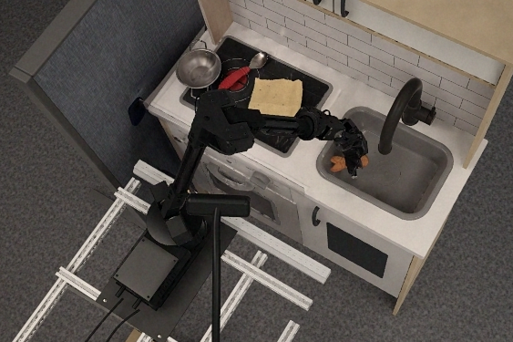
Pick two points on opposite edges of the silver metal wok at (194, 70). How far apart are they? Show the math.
True size ≈ 10.1 cm
Edges: (181, 83), (214, 52)
Size in pixels = √((214 − 181)² + (83 − 52)²) = 45 px
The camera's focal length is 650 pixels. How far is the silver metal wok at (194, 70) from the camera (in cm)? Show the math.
Distance from the camera = focal length × true size ÷ size in pixels = 650 × 10.1 ÷ 45 = 145.9 cm
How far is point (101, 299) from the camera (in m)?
1.254
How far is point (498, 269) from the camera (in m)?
1.856
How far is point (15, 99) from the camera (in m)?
2.211
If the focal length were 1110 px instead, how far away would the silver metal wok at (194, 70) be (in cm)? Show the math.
Distance from the camera = focal length × true size ÷ size in pixels = 1110 × 10.1 ÷ 45 = 249.1 cm
